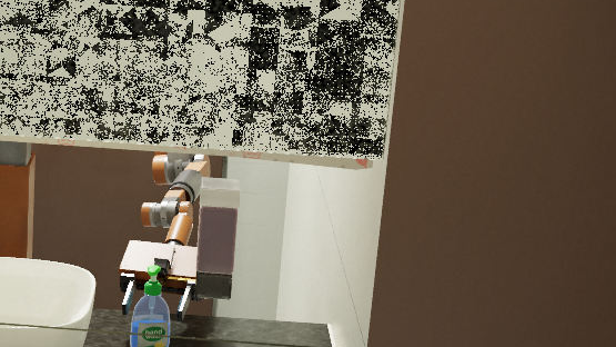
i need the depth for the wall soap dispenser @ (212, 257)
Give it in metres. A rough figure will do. 2.1 m
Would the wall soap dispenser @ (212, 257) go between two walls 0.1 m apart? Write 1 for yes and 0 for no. 1
